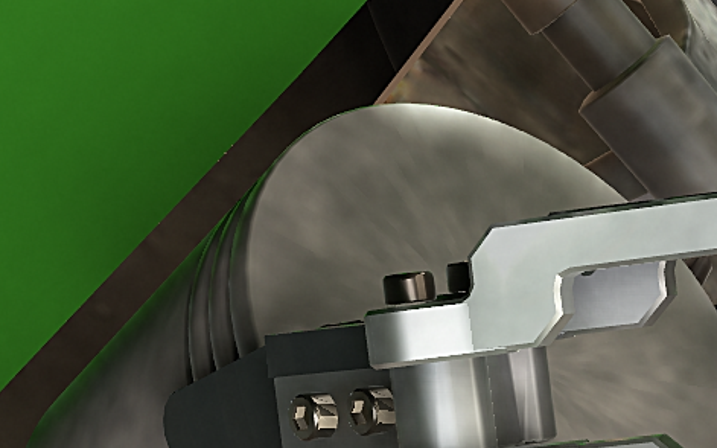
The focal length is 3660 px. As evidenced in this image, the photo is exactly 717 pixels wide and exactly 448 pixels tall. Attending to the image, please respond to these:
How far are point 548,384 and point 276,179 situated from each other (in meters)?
0.071

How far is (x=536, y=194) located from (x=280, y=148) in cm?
93.1

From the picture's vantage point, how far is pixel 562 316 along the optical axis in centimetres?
36.3

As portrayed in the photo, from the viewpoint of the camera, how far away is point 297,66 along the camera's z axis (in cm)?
53.4

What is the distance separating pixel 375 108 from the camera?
18.21 inches

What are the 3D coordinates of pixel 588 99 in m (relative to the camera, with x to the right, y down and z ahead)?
(0.038, -0.020, 0.604)

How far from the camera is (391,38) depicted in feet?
4.643

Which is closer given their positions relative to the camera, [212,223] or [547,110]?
[547,110]

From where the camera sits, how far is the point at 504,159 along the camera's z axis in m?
0.471

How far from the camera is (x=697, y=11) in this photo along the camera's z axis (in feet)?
2.068

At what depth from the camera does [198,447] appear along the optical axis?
43.3cm

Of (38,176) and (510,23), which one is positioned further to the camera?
(510,23)

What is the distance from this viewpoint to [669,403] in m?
0.462

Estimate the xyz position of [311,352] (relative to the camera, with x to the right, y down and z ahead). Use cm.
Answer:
(-0.5, 1.4, 40.2)

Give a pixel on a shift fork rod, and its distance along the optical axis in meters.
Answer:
(711, 112), 0.599 meters

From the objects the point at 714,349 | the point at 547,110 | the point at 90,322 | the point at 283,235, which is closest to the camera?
the point at 283,235

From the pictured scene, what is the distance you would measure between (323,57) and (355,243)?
99.4 cm

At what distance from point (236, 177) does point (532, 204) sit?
2.993 ft
